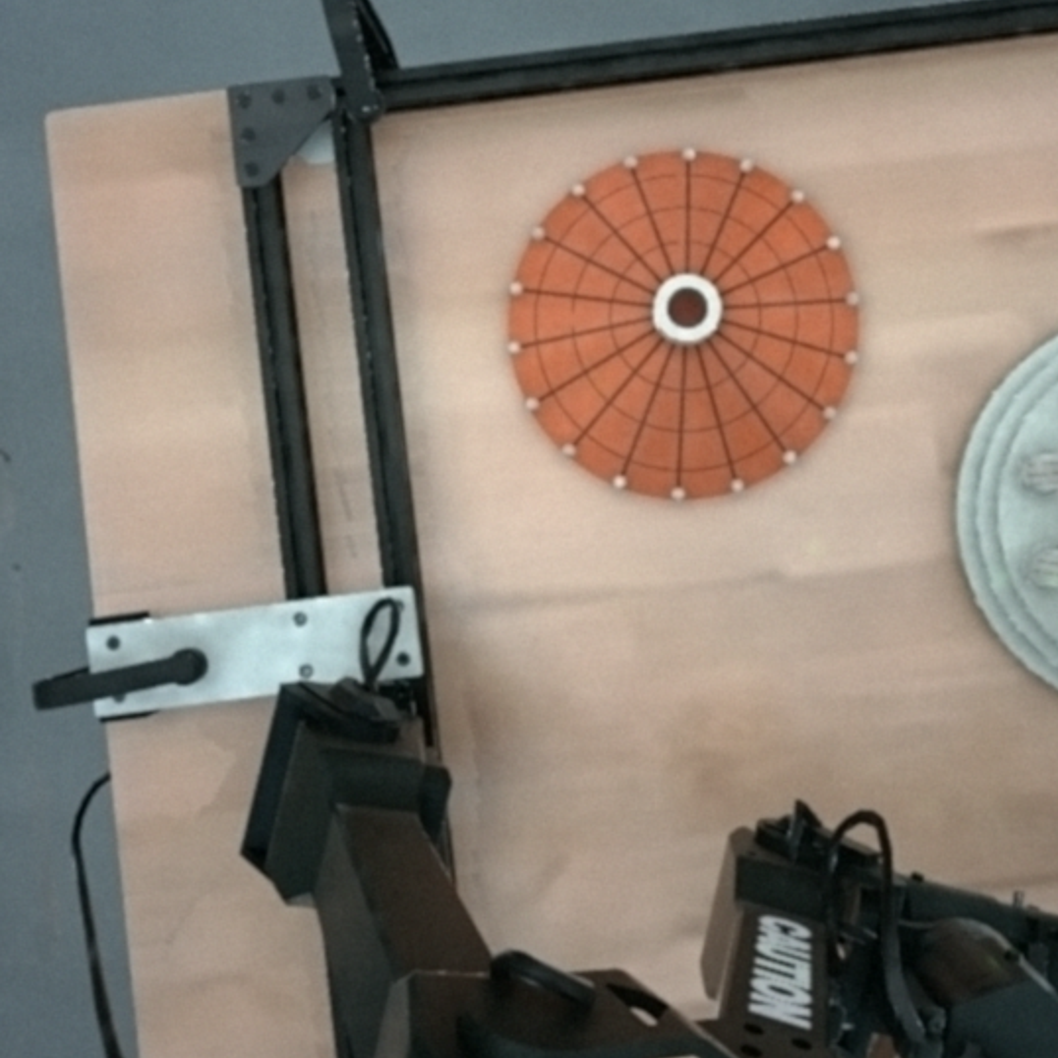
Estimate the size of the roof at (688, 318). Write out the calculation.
Actual span: about 20.5 cm
Endpoints: (559, 448), (807, 200)
Span in the image = sqrt((807 - 559)^2 + (448 - 200)^2) = 351 px
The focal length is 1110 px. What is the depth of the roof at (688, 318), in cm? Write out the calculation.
Distance = focal length * actual span / span in the image = 1110 * 20.5 / 351 = 64.8 cm
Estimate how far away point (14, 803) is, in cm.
148.0
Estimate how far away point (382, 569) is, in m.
0.63
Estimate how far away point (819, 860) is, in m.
0.47
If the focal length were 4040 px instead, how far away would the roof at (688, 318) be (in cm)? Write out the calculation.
Distance = focal length * actual span / span in the image = 4040 * 20.5 / 351 = 236.0 cm
